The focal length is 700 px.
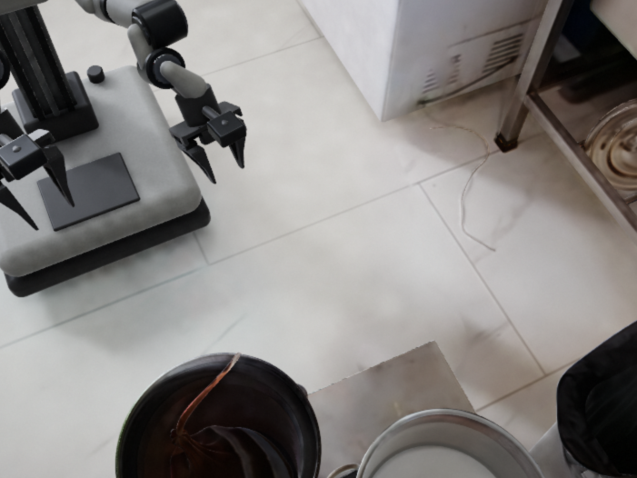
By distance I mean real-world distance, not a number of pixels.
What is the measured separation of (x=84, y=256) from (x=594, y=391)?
113.4 cm

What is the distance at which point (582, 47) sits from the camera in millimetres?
2130

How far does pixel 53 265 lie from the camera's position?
5.327 feet

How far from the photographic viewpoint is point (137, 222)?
63.70 inches

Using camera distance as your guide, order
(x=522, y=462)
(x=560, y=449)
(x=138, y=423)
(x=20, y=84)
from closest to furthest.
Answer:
1. (x=138, y=423)
2. (x=522, y=462)
3. (x=560, y=449)
4. (x=20, y=84)

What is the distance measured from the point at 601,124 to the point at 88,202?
1.21 meters

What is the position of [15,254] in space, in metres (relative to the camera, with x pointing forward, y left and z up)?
(1.544, 0.659, -0.035)

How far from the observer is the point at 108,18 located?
1.11m

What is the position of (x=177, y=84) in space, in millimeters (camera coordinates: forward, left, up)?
(1003, 200, 220)

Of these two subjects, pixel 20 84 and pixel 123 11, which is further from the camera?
pixel 20 84

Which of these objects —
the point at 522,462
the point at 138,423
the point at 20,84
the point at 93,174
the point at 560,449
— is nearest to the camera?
the point at 138,423

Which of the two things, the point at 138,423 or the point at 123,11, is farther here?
the point at 123,11

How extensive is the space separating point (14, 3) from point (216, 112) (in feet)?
1.51

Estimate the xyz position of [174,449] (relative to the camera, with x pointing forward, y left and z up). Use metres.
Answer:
(0.971, 0.198, -0.288)

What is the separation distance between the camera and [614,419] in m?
1.31

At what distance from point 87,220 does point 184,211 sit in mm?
218

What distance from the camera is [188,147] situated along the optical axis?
41.98 inches

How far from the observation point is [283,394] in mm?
861

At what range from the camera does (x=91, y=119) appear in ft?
5.51

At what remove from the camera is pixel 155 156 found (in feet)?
5.51

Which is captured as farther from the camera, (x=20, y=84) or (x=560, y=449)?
(x=20, y=84)

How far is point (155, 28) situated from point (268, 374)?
49.3 centimetres

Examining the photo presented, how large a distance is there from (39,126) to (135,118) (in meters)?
0.22
